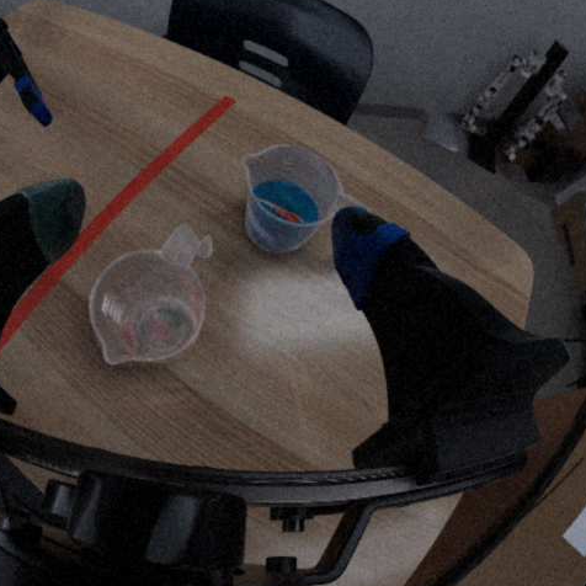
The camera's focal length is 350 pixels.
- distance the spot at (16,192) and the spot at (145,154)
A: 17 cm
B: 35 cm
- B: 35 cm
- distance the spot at (232,81) and the spot at (41,307)
A: 41 cm
B: 12 cm
C: 28 cm
D: 18 cm
- A: 41 cm
- distance the spot at (288,405) and the spot at (520,212)
A: 93 cm
B: 176 cm
C: 333 cm
- B: 176 cm
- Can you see whether the spot at (520,212) or the spot at (145,154) is farther from the camera?
A: the spot at (520,212)
B: the spot at (145,154)
- A: the spot at (520,212)
- Which is farther out, the spot at (16,192) or the spot at (41,307)?
A: the spot at (41,307)
B: the spot at (16,192)
- A: the spot at (41,307)
- what is distance of the spot at (232,81) to the camera
A: 10 cm
B: 44 cm
C: 21 cm
D: 5 cm
- B: 44 cm
